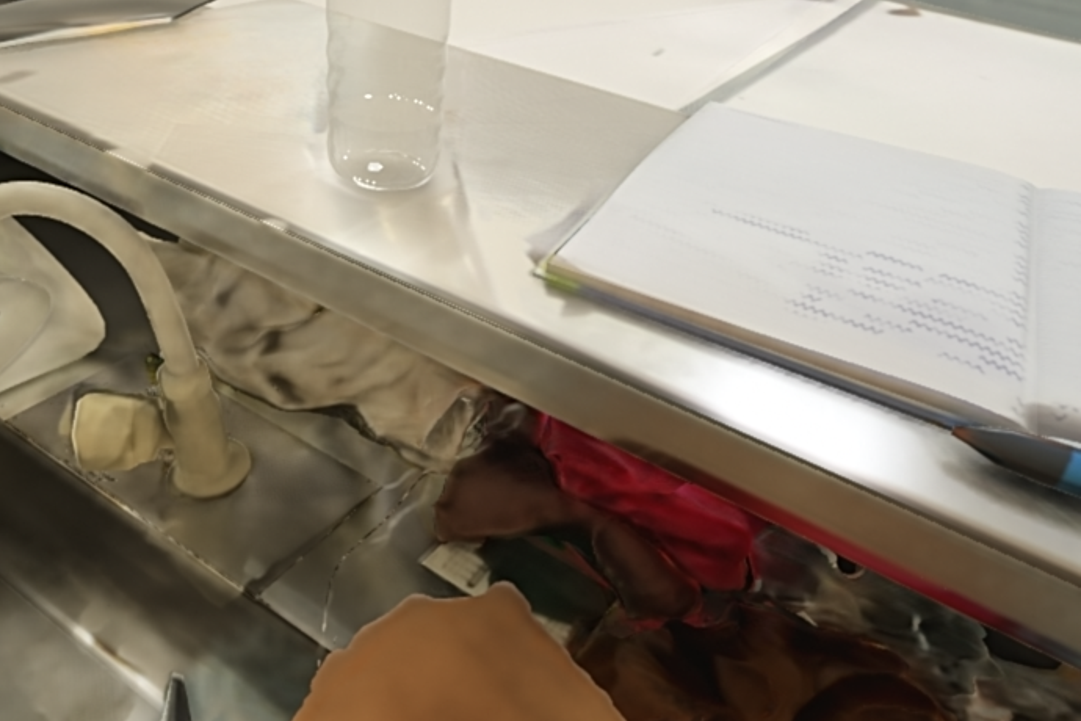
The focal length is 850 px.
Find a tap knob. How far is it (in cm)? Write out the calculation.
Position in the image: (135, 423)
Endpoints: (72, 433), (167, 428)
Span in pixels = √((167 - 72)² + (433 - 428)²) = 95 px
Actual span ≈ 5.6 cm
Distance = focal length × actual span / span in pixels = 850 × 5.6 / 95 = 50.1 cm
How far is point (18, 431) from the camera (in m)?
0.60
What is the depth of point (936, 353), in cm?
34.4
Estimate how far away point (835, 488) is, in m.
0.29
